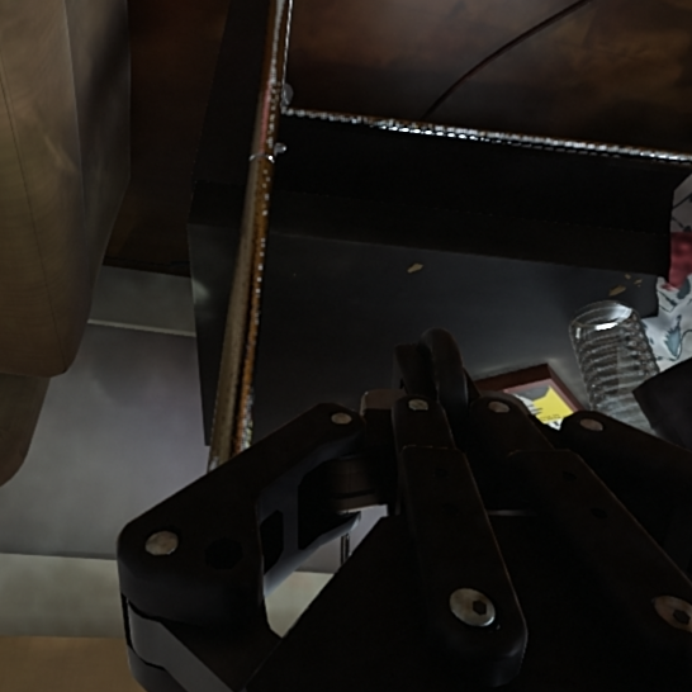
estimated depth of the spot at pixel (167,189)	97.6 cm.
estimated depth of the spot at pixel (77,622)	86.5 cm.
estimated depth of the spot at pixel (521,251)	46.5 cm.
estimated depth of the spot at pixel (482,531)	8.4 cm.
